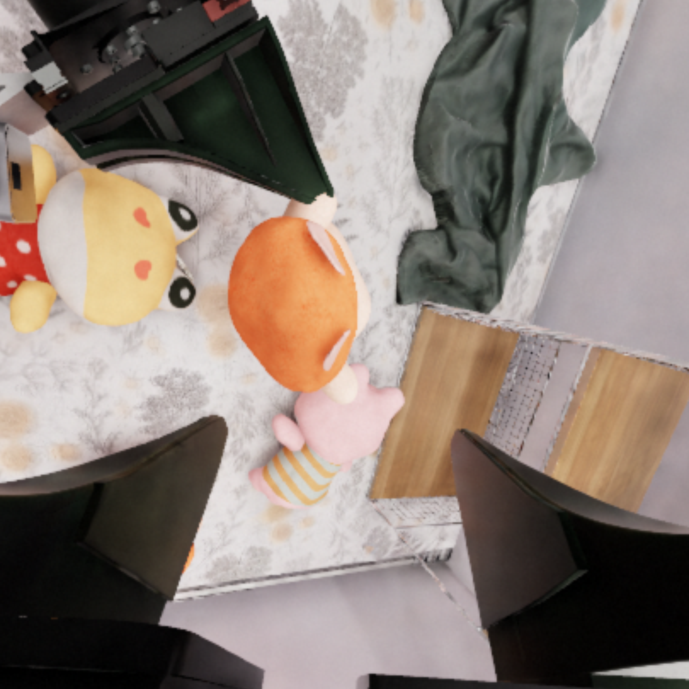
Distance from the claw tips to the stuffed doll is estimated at 6.6 centimeters.
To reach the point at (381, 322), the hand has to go right.
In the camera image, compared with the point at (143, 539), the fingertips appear higher.
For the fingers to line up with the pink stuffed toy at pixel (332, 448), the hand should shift 2.6 centimeters to the left.
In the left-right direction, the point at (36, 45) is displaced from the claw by 11.5 centimeters to the left.
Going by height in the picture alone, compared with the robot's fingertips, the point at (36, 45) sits higher.
